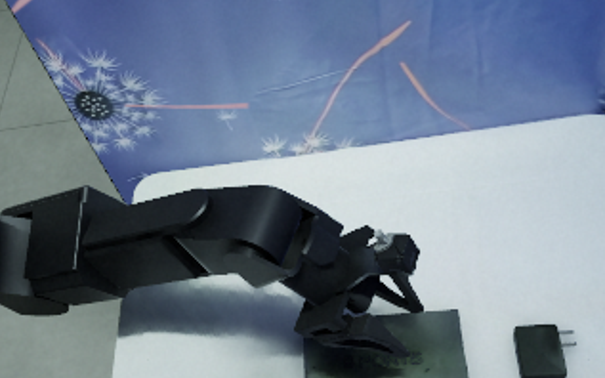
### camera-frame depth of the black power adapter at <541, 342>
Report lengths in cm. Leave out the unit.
70.4

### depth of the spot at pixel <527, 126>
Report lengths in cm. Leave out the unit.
89.5

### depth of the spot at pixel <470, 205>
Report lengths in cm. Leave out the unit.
83.8

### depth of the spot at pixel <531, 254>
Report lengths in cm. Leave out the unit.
78.8

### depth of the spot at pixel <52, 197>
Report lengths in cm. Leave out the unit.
73.4

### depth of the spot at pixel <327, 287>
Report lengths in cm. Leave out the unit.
62.1

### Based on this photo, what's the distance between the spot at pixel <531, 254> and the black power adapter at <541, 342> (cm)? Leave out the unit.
11.4

